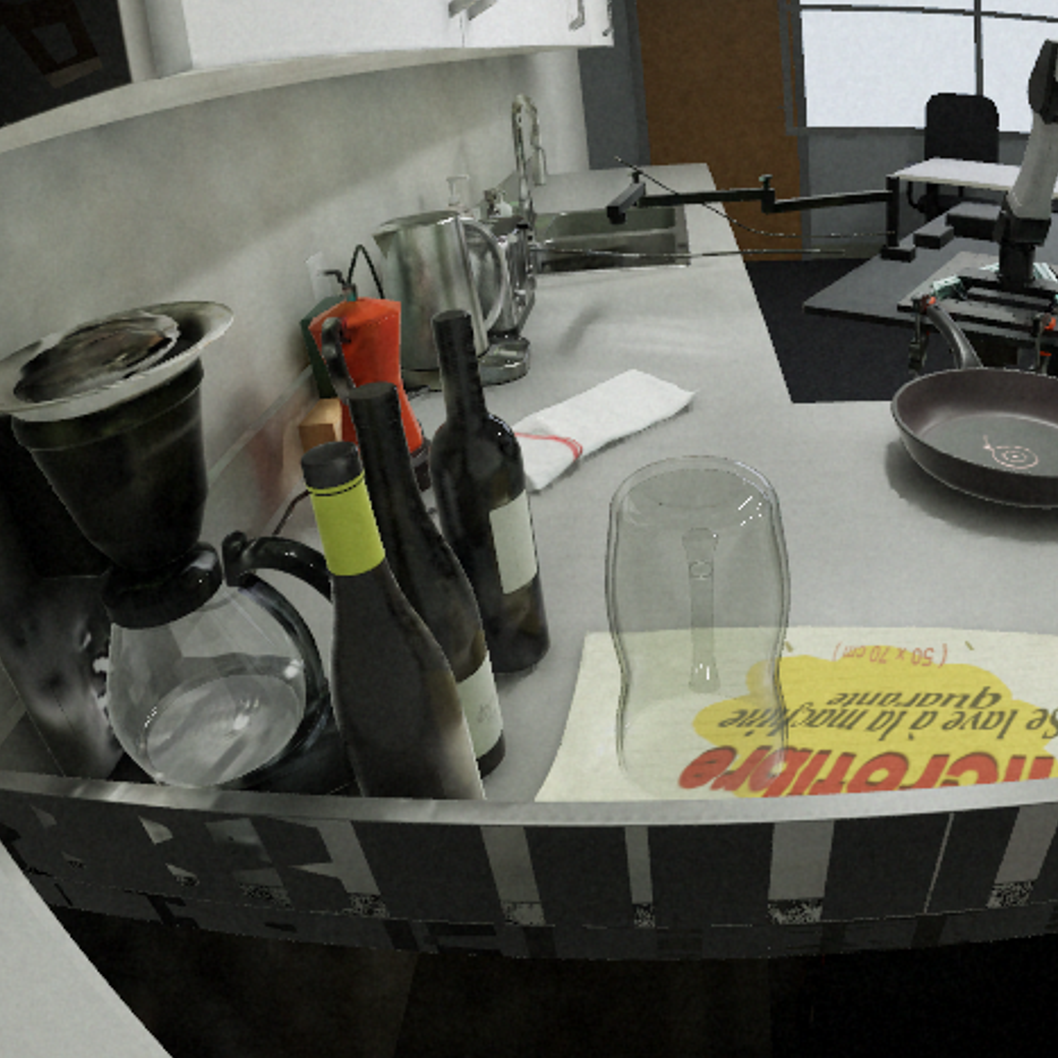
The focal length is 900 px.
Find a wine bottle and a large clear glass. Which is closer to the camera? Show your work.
Wine bottle: pixel (483, 506), depth ≈ 66.7 cm
Large clear glass: pixel (664, 630), depth ≈ 52.5 cm
Depths: 52.5 < 66.7
Closer: large clear glass
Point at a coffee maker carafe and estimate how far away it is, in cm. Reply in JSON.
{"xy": [175, 714], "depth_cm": 56.2}
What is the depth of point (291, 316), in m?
1.15
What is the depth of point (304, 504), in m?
1.07
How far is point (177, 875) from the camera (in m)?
0.59
